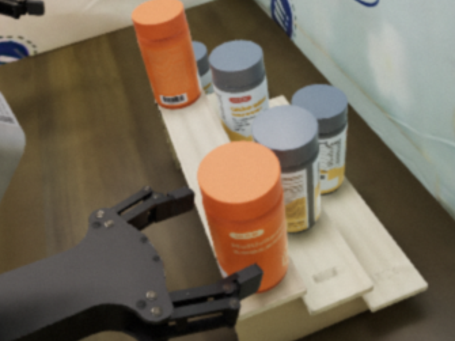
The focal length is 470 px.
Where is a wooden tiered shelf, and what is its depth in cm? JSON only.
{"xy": [338, 254], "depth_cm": 40.0}
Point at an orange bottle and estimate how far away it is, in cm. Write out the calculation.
Location: (185, 87)
Opposite edges: (148, 74), (195, 62)
Apparent size = √((195 − 148)² + (74 − 62)²) = 49 px
True size ≈ 5.1 cm
Distance = focal length × true size / apparent size = 470 × 5.1 / 49 = 48.9 cm
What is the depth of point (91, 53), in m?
0.861
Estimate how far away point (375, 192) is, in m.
0.542
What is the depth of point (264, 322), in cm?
39.4
